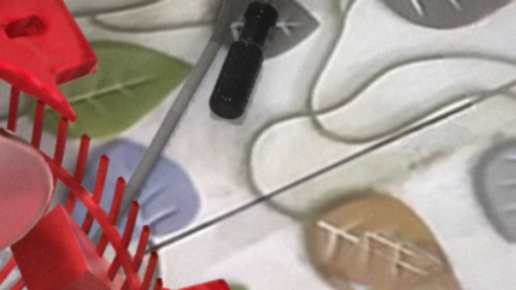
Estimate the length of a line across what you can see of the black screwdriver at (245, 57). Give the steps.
Physical size ~ 1.4 cm
Edges: (228, 51), (261, 64)
Size in pixels = sqrt((261 - 228)**2 + (64 - 51)**2) = 35 px
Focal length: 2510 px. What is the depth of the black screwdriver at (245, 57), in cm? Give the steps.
Distance from the camera = focal length * physical size / size in pixels = 2510 * 1.4 / 35 = 100.4 cm
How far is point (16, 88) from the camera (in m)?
0.868
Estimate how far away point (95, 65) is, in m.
0.869
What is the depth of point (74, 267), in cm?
84.4
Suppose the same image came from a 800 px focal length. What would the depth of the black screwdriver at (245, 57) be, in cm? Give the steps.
Distance from the camera = focal length * physical size / size in pixels = 800 * 1.4 / 35 = 32.0 cm
